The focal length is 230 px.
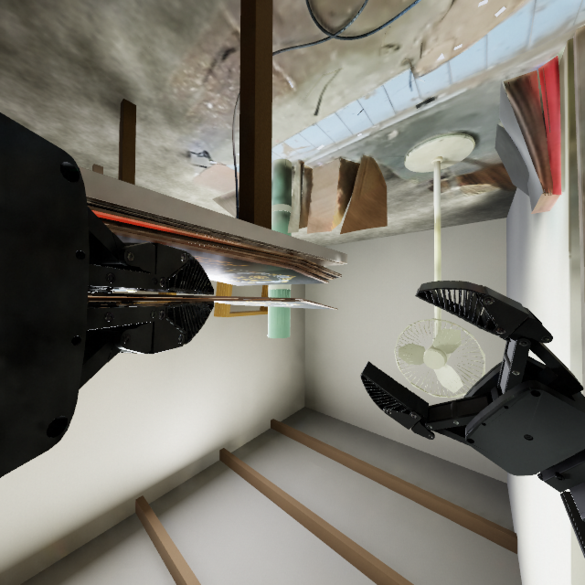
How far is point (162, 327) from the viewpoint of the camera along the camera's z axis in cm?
12.4

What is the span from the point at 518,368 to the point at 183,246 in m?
0.290

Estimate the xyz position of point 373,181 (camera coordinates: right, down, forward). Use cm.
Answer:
(51.6, -70.8, 145.7)

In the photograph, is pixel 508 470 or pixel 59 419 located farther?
pixel 508 470

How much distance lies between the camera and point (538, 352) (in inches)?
6.74

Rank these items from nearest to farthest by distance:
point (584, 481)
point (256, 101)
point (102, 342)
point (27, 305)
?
point (27, 305) → point (102, 342) → point (584, 481) → point (256, 101)

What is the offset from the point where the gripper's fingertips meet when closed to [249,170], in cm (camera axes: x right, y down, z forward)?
(-1.1, -25.1, 27.2)

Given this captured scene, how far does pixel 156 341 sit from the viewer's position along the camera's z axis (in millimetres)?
119

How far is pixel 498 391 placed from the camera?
0.206 metres

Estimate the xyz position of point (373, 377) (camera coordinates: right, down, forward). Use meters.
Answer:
(0.090, 0.095, 0.255)

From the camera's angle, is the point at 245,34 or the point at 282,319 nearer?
the point at 245,34

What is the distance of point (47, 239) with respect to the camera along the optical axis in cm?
5.8

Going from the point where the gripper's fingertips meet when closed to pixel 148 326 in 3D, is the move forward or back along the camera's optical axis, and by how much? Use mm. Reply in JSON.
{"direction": "back", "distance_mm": 76}

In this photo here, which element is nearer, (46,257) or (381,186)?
(46,257)

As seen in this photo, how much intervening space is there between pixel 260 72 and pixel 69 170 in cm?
57.6

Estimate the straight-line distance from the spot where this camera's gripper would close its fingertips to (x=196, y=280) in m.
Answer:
0.035

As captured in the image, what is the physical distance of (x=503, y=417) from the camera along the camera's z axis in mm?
180

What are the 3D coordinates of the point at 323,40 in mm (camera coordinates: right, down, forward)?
(104, -855, 775)

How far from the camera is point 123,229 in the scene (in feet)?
0.536

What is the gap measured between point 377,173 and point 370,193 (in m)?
0.139

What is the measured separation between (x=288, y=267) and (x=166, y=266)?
0.227 m

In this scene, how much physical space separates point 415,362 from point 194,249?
1.465 metres

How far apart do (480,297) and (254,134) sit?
0.475 meters

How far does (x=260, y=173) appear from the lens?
0.463m

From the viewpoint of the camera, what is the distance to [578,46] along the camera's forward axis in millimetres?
744

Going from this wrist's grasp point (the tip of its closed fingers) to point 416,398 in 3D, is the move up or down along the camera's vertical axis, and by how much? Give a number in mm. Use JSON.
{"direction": "down", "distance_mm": 112}

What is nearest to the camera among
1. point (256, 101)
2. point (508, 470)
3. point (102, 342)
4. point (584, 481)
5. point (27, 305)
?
point (27, 305)
